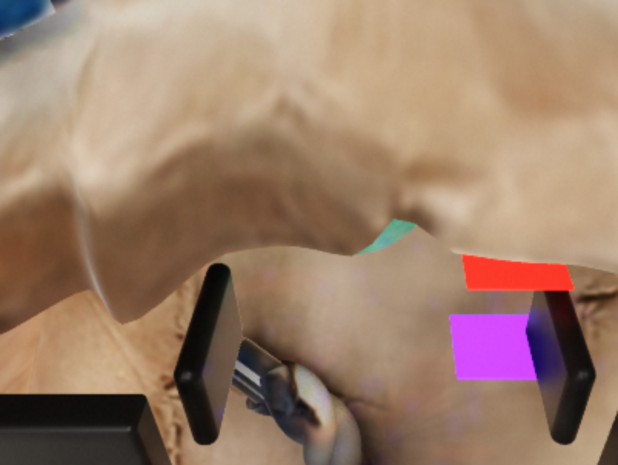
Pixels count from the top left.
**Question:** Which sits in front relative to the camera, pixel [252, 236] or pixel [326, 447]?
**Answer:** Pixel [252, 236]

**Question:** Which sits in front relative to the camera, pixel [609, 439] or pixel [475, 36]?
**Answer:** Pixel [475, 36]

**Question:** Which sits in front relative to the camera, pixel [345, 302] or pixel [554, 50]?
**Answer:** Pixel [554, 50]

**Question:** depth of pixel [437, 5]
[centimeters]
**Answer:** 6.2 centimeters

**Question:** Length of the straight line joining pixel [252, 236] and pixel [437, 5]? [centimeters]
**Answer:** 3.0 centimeters

